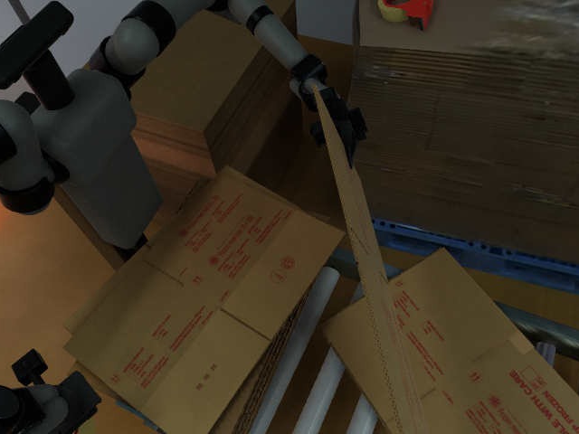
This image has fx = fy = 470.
In the depth comparison of the tape cutter near (422,8) and the flat carton near (228,416), the closer one is the flat carton.
Of point (478,175) and point (572,145), the one in front from the camera's view is point (572,145).
Along the camera's viewing axis, point (564,202) is 1.57 m out.
From the viewpoint of this photo, point (371,186) is 1.81 m away.
In camera coordinates, point (425,45) has a depth of 1.24 m.
